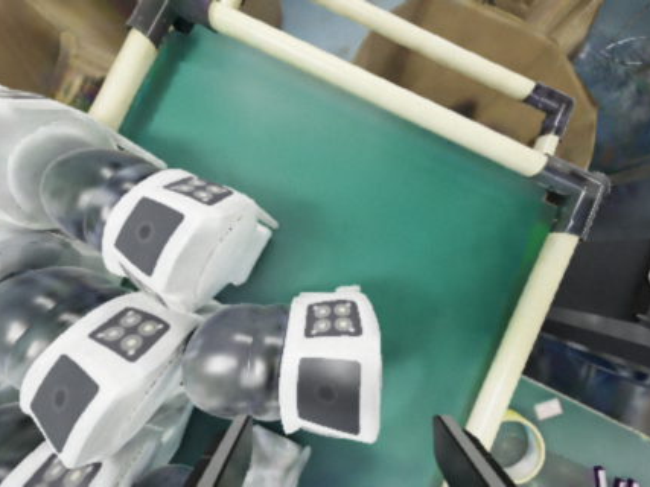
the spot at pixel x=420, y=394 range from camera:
30 cm
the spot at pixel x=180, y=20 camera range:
30 cm
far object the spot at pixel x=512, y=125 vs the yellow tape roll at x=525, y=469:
the spot at pixel x=512, y=125
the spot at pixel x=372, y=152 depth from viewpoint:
31 cm
